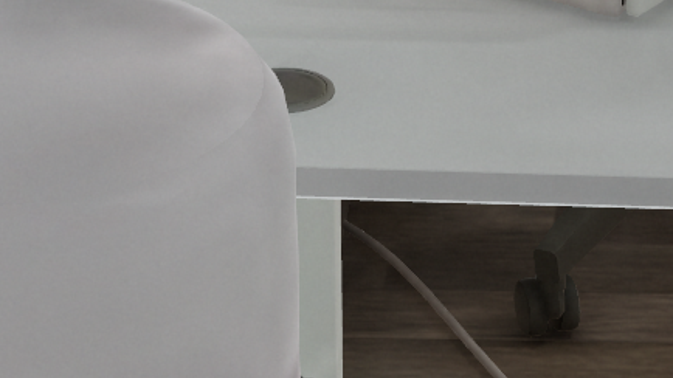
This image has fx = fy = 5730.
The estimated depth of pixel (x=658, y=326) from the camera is 506 cm.
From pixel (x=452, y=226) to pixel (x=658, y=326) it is 28 cm.
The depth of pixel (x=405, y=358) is 502 cm.
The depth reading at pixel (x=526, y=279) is 503 cm.
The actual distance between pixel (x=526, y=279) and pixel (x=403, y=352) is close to 13 cm.
